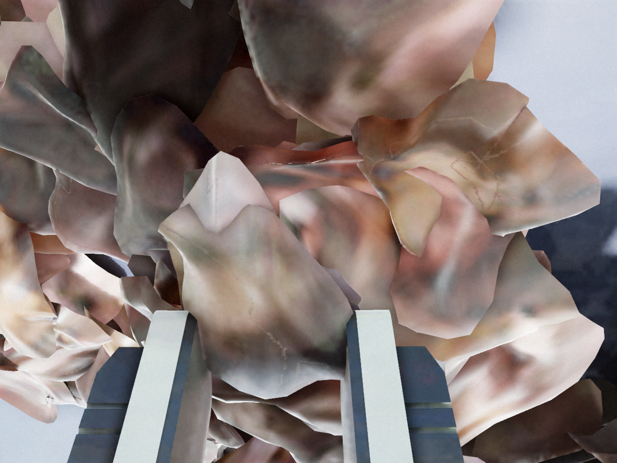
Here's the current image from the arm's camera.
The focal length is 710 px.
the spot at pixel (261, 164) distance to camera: 5.3 in
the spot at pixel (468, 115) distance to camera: 4.4 in
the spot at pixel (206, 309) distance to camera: 3.8 in
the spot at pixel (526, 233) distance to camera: 6.3 in
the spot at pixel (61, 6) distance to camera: 6.6 in
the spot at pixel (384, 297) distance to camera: 5.7 in
